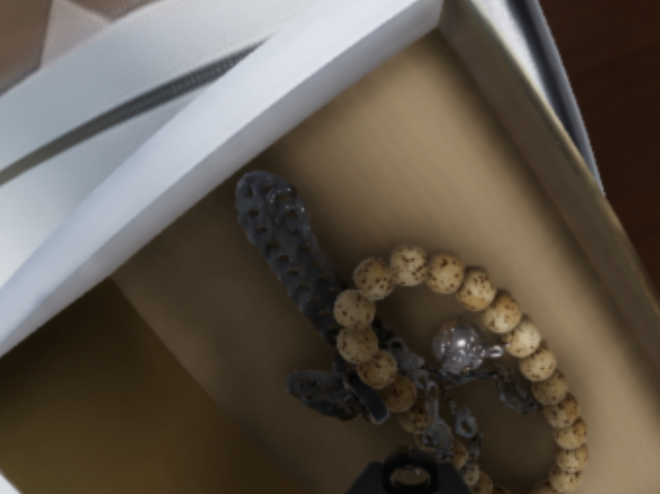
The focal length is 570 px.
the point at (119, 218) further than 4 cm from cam Yep.
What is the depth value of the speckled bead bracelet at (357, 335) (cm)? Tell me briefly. It's 13.4 cm away.
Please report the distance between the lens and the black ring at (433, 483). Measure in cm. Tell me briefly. The black ring at (433, 483) sits about 12.3 cm away.
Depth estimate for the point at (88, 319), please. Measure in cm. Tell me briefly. It's roughly 14.2 cm from the lens.
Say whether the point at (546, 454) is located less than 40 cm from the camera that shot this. Yep.
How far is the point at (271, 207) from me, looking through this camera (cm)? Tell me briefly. Its depth is about 13.7 cm.
